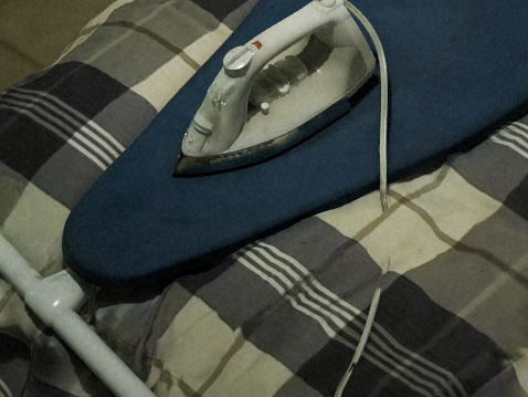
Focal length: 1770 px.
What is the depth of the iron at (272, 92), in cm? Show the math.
True size ≈ 23.6 cm
Opposite edges: (179, 149), (364, 37)
Apparent size = √((364 − 179)² + (149 − 37)²) = 216 px
Distance = focal length × true size / apparent size = 1770 × 23.6 / 216 = 193.4 cm
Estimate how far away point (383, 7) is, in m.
2.073
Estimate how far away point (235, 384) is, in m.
1.785
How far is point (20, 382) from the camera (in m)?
1.915
